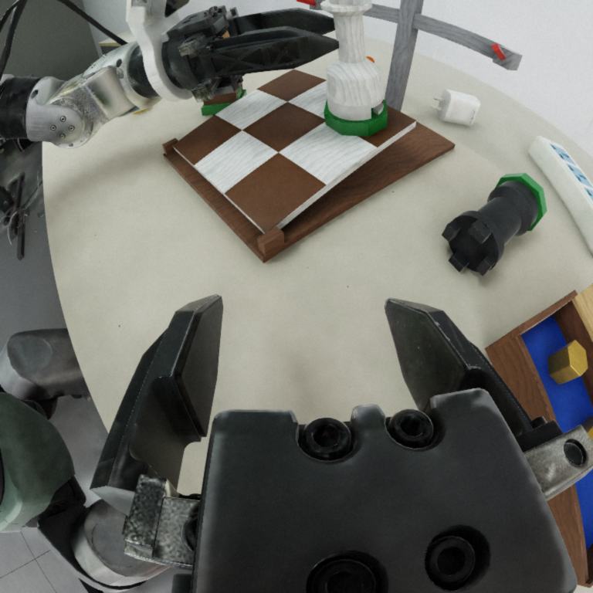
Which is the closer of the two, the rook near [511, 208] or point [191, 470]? Point [191, 470]
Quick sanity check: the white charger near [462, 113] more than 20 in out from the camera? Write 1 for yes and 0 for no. 0
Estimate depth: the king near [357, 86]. 5.6 in
